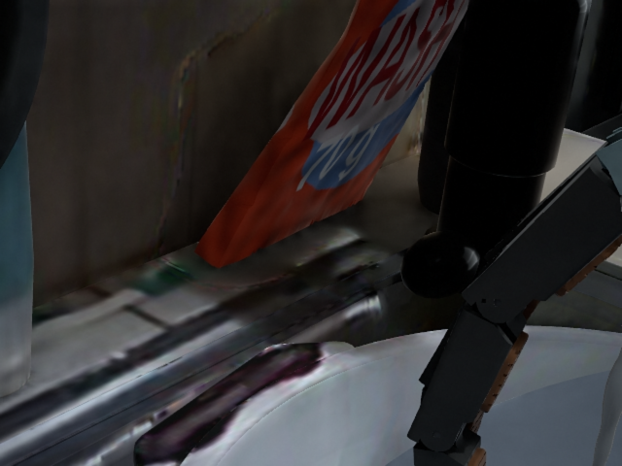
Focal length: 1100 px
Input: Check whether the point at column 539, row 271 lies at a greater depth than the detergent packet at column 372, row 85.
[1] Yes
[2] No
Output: [2] No
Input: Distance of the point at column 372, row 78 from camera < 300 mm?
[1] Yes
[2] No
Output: [2] No
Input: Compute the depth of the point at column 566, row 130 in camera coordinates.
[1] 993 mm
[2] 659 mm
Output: [2] 659 mm
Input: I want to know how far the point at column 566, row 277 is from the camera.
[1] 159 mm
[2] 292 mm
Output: [2] 292 mm
